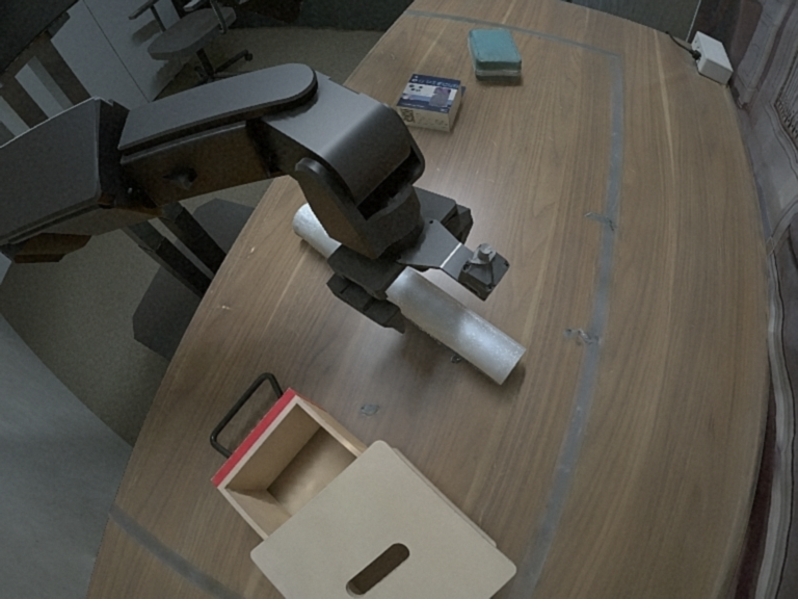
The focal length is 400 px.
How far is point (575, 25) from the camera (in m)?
0.672
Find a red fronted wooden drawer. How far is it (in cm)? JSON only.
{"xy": [286, 463], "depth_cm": 37.9}
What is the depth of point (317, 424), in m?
0.389
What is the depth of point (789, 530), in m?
0.231
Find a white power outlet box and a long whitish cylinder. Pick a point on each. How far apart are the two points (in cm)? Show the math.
White power outlet box: pixel (708, 62), depth ~ 55.8 cm
Long whitish cylinder: pixel (480, 340), depth ~ 38.1 cm
Offset across the image ~ 77.6 cm
Depth offset = 55.8 - 38.1 = 17.7 cm
Total distance = sqrt(offset across the image**2 + depth offset**2) = sqrt(77.6**2 + 17.7**2) = 79.6 cm
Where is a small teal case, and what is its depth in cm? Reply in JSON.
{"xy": [502, 60], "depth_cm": 55.6}
